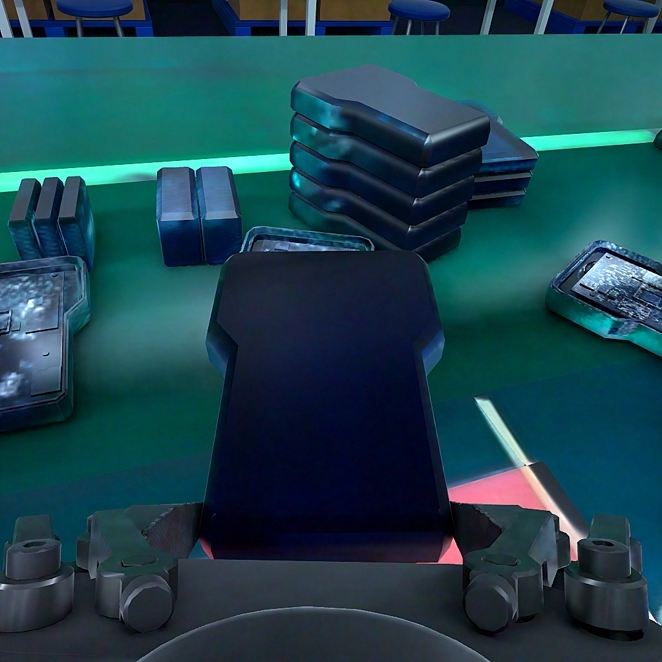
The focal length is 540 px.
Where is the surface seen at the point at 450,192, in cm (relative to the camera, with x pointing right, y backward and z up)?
(9.6, -42.6, 11.0)

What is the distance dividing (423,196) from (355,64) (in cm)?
57.2

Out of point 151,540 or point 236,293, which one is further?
point 236,293

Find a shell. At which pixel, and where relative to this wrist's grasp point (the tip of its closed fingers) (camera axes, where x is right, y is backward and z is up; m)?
(354, 342), offset (0.011, -0.027, 0.057)

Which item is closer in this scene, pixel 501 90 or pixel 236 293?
pixel 236 293

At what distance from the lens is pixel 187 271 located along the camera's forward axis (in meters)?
0.434

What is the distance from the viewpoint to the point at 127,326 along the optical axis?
38.2 centimetres

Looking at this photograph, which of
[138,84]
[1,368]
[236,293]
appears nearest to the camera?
[236,293]

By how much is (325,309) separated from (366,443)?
68 mm

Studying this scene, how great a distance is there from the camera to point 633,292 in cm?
42.3

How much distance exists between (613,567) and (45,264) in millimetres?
418

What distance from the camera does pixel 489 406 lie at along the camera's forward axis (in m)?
0.351

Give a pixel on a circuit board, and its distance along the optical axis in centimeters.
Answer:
(588,289), 42.1 centimeters

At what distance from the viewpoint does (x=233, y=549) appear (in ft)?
0.534

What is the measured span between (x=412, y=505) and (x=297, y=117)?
0.370 metres

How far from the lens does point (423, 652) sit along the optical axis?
0.136 ft

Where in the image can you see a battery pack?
(182, 236)

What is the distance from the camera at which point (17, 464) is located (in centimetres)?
29.6

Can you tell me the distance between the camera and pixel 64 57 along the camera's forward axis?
0.789m

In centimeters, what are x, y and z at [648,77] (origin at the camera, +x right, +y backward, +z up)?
(55.4, -93.3, 44.1)
